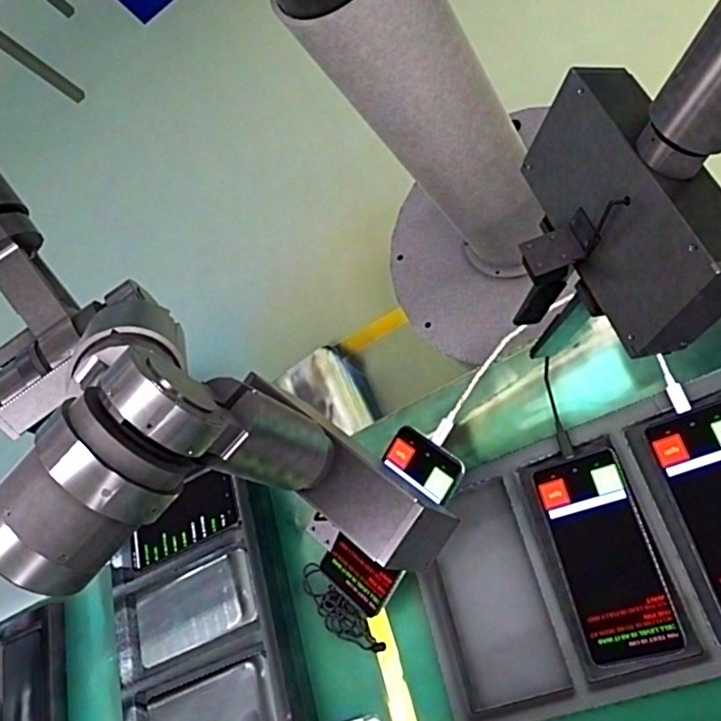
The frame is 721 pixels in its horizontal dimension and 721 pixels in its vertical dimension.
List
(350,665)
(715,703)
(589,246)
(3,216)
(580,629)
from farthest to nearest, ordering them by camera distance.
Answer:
(350,665), (3,216), (580,629), (715,703), (589,246)

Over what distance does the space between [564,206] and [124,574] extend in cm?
62.5

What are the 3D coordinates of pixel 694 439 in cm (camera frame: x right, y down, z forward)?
(26.5, 6.2, 49.4)

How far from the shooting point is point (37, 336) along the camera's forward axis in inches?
21.78

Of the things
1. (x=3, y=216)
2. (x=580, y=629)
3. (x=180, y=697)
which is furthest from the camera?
(x=180, y=697)

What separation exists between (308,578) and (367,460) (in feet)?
1.010

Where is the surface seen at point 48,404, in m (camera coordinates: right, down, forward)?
(-0.253, 0.035, 0.534)

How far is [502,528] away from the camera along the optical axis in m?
0.573

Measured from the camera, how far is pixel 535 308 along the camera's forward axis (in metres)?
0.485

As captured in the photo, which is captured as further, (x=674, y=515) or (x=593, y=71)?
(x=674, y=515)

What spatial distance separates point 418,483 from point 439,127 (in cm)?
43.2

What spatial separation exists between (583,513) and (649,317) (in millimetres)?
231

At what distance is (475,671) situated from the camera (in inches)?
21.71

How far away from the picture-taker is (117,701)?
748 mm

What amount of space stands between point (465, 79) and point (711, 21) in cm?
47.1

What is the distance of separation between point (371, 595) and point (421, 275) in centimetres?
73.0

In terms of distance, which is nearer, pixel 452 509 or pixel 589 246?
pixel 589 246

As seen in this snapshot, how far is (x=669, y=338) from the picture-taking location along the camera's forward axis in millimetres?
360

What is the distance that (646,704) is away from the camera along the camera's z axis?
19.11 inches

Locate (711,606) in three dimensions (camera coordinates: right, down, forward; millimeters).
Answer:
(267, 186, 476)

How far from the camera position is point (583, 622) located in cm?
50.8

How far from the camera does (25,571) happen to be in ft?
0.897
